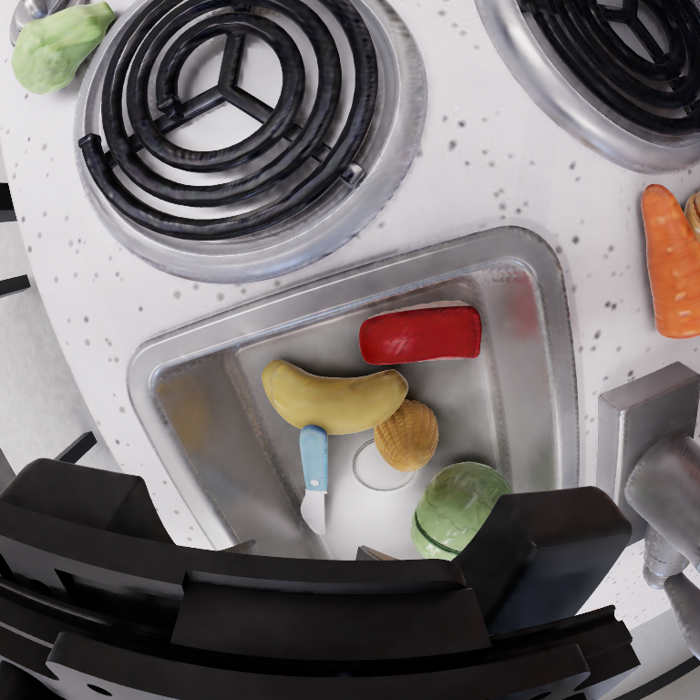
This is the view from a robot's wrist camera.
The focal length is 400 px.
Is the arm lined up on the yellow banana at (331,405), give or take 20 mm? no
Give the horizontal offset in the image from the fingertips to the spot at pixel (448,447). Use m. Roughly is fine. right 0.08 m
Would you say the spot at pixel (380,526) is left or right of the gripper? right
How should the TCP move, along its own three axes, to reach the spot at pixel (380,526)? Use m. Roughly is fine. right 0.05 m, down 0.08 m and forward 0.08 m
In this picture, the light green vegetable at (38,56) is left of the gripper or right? left
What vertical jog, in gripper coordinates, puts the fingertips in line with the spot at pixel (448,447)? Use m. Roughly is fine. down 0.01 m
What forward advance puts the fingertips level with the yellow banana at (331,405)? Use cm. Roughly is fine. 6 cm
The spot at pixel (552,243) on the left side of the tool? no
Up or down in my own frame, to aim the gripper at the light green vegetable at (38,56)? up
